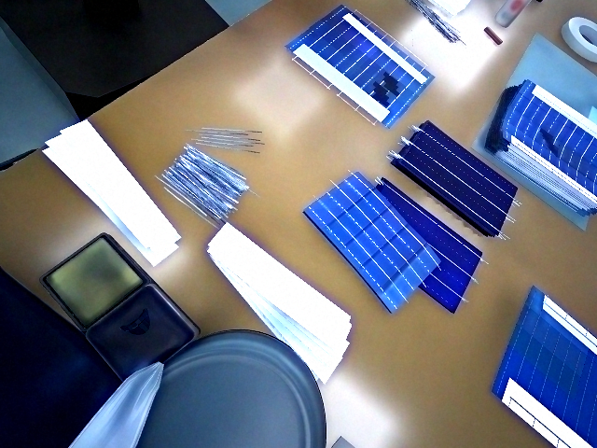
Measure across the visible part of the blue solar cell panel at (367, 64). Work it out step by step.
Real size ≈ 21.6 cm
Endpoints: (315, 23), (414, 101)
Size in the image = √((414 − 315)² + (101 − 23)²) = 126 px
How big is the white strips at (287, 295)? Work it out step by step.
Real size ≈ 18.0 cm
Endpoints: (216, 240), (345, 339)
Size in the image = √((345 − 216)² + (339 − 240)²) = 163 px
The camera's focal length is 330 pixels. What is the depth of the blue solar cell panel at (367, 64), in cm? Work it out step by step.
Depth = focal length × real size ÷ size in the image = 330 × 21.6 ÷ 126 = 56.6 cm
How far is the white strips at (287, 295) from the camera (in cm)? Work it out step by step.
Depth = focal length × real size ÷ size in the image = 330 × 18.0 ÷ 163 = 36.4 cm
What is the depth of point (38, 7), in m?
1.032
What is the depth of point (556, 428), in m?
0.403
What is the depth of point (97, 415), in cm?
26.3
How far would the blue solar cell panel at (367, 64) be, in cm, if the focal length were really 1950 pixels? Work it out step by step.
Depth = focal length × real size ÷ size in the image = 1950 × 21.6 ÷ 126 = 334.3 cm
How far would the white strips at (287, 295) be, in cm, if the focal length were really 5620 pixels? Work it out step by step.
Depth = focal length × real size ÷ size in the image = 5620 × 18.0 ÷ 163 = 620.6 cm
